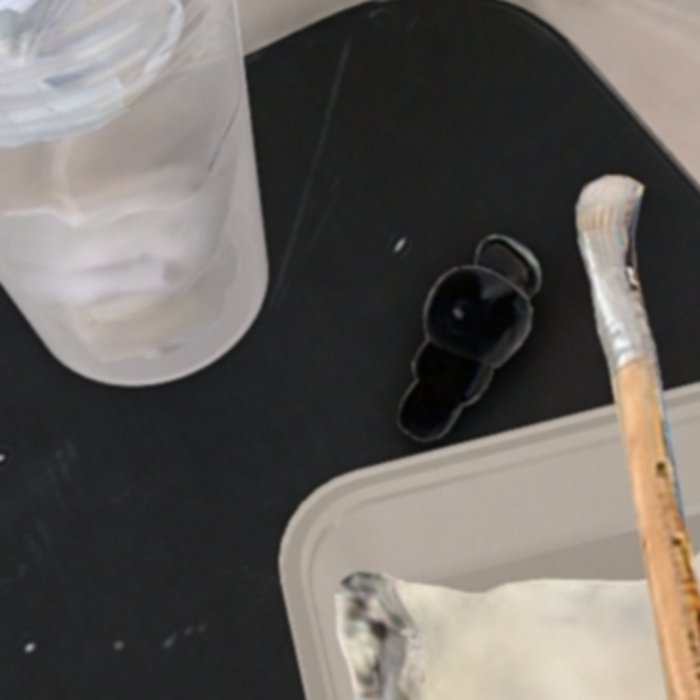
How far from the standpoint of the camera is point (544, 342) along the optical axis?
36.8 centimetres

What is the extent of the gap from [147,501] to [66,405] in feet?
0.120

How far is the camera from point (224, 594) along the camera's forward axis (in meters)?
0.343

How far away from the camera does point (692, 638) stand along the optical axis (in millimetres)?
279

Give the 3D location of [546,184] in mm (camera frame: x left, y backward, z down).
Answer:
(-51, -393, -43)

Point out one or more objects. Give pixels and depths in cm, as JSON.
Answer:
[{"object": "small black trinket", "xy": [465, 301], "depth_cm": 35.4}, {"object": "clear container", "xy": [151, 288], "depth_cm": 33.3}]

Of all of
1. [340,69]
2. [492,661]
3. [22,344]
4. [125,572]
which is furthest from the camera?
[340,69]

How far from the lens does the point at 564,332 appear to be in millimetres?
369

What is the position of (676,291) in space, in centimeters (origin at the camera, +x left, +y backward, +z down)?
(-8.0, -37.1, -1.4)

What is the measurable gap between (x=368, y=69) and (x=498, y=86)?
0.122 ft

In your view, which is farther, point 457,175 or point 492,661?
point 457,175

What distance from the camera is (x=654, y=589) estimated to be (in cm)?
28.5

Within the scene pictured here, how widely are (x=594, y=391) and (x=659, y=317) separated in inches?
1.03

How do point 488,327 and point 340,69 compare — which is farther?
point 340,69

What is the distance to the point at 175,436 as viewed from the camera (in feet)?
1.203

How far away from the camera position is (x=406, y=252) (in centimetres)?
38.7

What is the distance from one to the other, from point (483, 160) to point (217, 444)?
0.106m

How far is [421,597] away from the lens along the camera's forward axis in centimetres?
33.0
